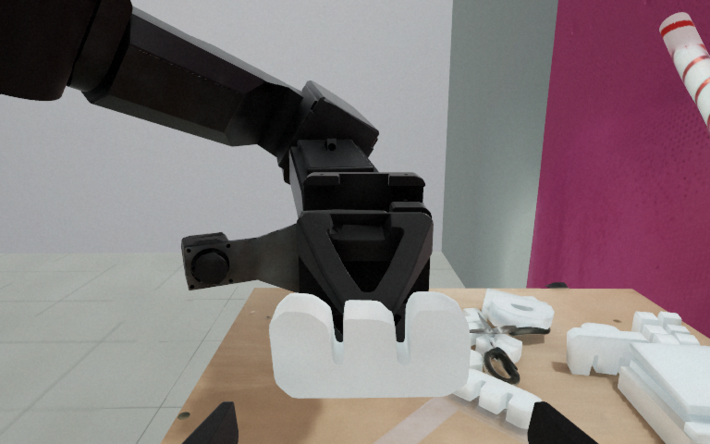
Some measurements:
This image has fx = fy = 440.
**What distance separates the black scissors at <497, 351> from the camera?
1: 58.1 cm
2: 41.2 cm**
2

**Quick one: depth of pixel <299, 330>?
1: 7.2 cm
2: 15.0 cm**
2

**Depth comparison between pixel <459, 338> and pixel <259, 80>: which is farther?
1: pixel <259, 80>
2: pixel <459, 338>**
1

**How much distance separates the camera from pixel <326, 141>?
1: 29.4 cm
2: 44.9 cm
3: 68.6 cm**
2

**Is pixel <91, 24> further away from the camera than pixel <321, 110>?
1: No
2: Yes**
1

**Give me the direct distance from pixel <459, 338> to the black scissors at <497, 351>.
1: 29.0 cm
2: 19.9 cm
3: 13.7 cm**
1

